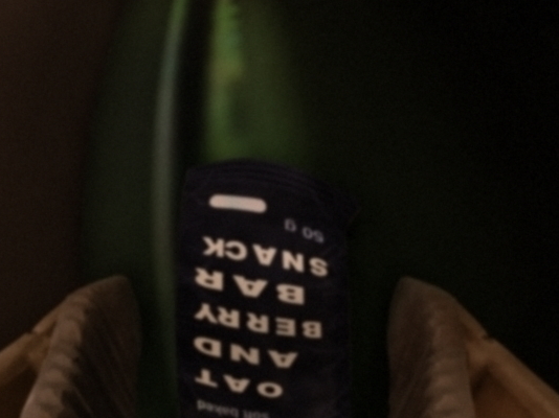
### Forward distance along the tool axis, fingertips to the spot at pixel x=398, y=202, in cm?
~2.5 centimeters.

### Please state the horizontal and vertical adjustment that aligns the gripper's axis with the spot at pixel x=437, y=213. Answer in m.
Right: 0.074 meters and up: 0.025 meters.

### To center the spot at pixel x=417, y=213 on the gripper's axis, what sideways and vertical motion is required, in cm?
Right: 6.4 centimeters and up: 2.5 centimeters.

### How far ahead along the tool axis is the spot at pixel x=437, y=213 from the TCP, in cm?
~2.2 centimeters.

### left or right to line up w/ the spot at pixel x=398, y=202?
Right.

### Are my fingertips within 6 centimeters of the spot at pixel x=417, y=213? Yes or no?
No.

